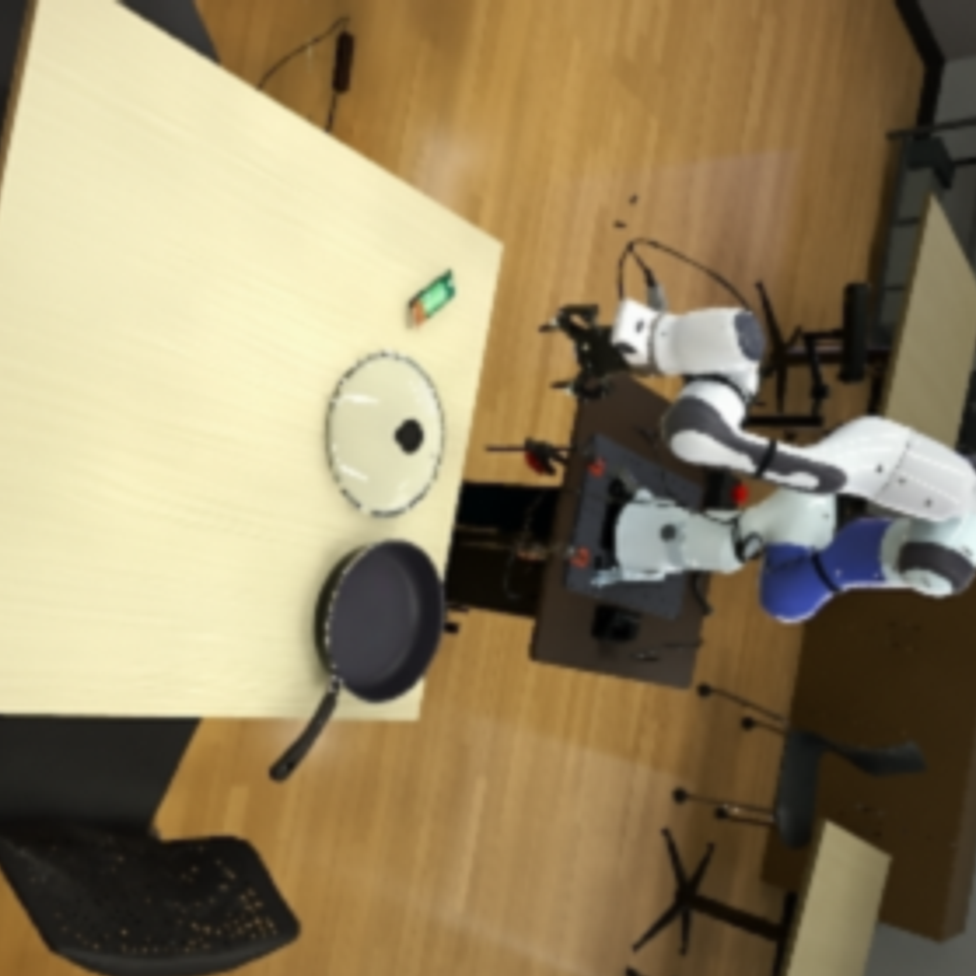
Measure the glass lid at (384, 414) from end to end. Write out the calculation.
True size ≈ 27.1 cm
Edge pixels: (384, 354), (384, 516)
Size in pixels = 516 − 354 = 162 px
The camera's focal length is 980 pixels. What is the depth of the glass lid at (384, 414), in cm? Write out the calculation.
Depth = focal length × true size ÷ size in pixels = 980 × 27.1 ÷ 162 = 163.9 cm
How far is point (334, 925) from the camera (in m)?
2.719
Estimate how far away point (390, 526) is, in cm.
169.9
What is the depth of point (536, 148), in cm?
302.3
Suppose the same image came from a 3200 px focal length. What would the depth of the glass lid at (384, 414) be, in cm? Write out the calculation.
Depth = focal length × true size ÷ size in pixels = 3200 × 27.1 ÷ 162 = 535.3 cm
